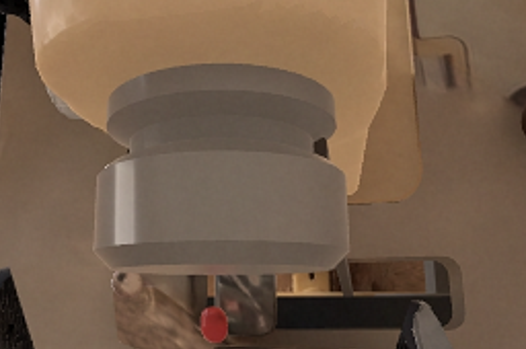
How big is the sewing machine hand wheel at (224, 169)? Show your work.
Physical span ≈ 6.2 cm
Opposite edges: (102, 169), (340, 169)
Span in the image = 340 - 102 = 238 px
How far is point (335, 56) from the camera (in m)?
0.132
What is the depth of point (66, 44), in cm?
12.5
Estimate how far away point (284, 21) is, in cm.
11.5
